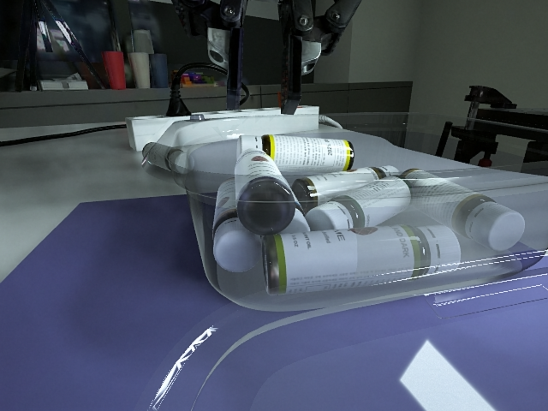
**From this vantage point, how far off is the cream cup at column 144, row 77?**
141.1 cm

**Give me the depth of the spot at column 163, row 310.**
12.6 cm

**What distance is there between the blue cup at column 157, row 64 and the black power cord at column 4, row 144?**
110.4 cm

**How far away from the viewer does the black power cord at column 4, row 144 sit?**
48.3 cm

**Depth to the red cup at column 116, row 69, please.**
132.6 cm

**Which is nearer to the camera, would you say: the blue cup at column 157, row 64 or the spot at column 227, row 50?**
The spot at column 227, row 50

